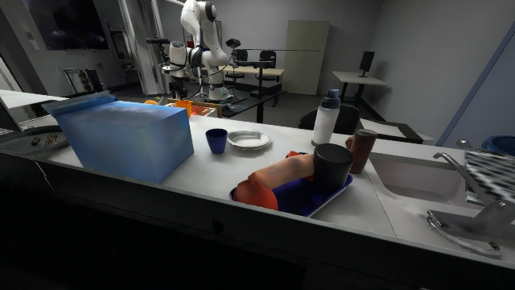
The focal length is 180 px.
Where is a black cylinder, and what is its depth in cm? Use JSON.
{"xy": [333, 164], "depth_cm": 44.8}
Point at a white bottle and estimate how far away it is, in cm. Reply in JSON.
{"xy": [323, 136], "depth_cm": 70.9}
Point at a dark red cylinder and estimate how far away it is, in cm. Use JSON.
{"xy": [361, 147], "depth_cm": 53.8}
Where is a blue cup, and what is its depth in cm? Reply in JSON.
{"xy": [216, 135], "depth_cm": 68.8}
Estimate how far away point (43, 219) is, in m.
0.60
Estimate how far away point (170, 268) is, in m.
0.60
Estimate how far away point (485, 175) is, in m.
0.60
